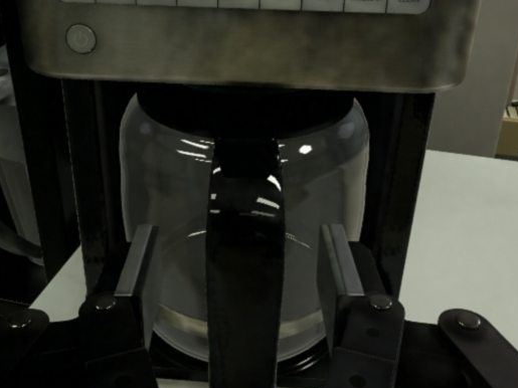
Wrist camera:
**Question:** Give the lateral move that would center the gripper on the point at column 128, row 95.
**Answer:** Estimate: 7.2 cm to the left.

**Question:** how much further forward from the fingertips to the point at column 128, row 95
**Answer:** 19.1 cm forward.

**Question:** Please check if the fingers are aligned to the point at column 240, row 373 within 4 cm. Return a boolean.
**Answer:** false

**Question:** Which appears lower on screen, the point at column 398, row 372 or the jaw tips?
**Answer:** The point at column 398, row 372 is lower in the picture.

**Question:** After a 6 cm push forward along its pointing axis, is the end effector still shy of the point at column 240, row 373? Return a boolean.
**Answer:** false

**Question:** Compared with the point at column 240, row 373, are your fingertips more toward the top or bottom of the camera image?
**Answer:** The fingertips are closer to the top edge than the point at column 240, row 373.

